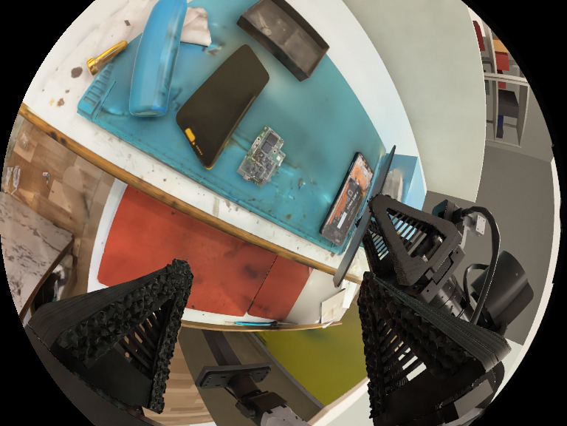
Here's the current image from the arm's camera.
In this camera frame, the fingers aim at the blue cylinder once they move up.
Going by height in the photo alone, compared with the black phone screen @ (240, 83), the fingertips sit lower.
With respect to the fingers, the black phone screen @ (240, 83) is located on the left.
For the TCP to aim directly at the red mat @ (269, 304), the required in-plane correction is 3 centimetres left and 25 centimetres down.
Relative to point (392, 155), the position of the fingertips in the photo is lower.
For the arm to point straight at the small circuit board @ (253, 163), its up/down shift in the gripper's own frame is 3 centimetres up.
